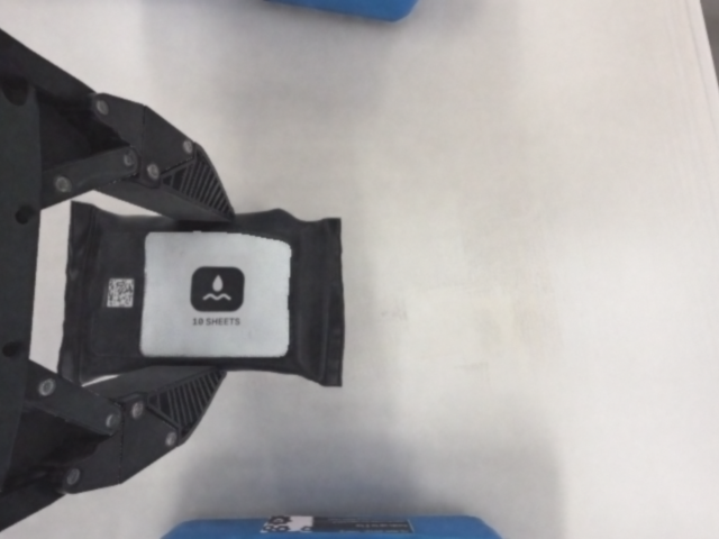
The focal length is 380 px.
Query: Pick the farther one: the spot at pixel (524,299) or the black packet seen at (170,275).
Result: The spot at pixel (524,299)
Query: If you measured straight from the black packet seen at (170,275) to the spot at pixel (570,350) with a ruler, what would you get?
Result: Approximately 25.0 cm
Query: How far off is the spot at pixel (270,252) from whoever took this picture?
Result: Approximately 17.7 cm
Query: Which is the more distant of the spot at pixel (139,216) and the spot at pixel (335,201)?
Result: The spot at pixel (335,201)
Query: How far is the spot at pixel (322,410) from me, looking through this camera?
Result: Approximately 24.3 cm
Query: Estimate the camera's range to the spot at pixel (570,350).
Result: Approximately 26.0 cm
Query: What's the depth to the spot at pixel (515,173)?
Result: Approximately 26.6 cm
